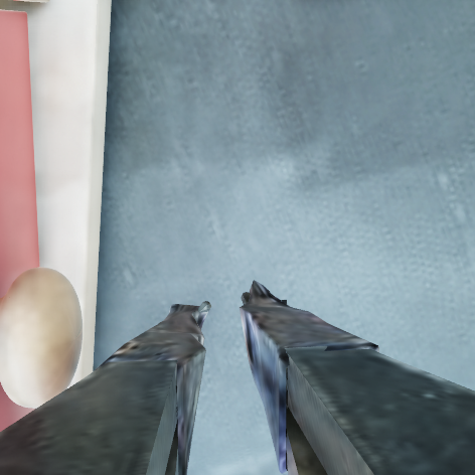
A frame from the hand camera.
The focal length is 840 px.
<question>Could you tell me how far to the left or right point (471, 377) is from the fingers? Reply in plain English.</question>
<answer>About 5.7 cm to the right, I think.</answer>
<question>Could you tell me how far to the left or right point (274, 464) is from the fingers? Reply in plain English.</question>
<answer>About 1.4 cm to the right, I think.</answer>
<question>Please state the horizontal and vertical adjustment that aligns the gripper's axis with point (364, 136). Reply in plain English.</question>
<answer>Go 3.3 cm to the right and 1.7 cm up.</answer>
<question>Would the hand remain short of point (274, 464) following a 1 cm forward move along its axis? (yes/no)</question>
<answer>yes</answer>
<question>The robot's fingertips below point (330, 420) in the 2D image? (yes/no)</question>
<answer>No.</answer>
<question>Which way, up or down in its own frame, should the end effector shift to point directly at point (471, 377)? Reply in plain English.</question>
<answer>In gripper coordinates, pointing straight at point (471, 377) requires the gripper to move down.</answer>
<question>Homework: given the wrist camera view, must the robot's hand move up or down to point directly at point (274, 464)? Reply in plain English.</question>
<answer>In the picture, down.</answer>
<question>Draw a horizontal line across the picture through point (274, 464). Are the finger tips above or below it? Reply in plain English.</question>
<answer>In the picture, the finger tips are above point (274, 464).</answer>
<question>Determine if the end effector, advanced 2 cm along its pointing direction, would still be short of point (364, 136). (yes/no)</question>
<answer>yes</answer>
